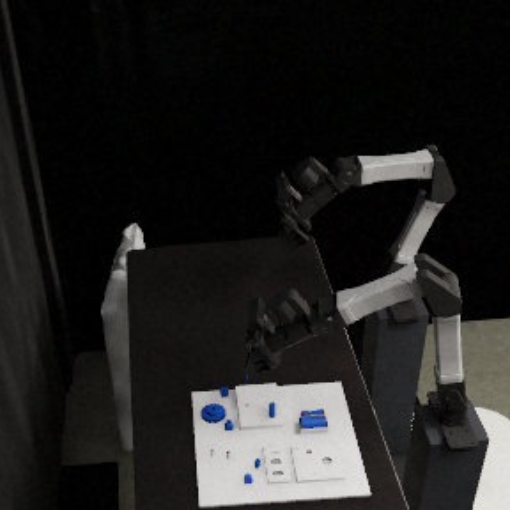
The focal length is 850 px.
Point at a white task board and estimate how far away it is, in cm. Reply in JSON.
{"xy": [309, 475], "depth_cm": 193.7}
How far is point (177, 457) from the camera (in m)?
2.025
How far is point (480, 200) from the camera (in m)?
3.348
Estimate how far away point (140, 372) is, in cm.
227.0
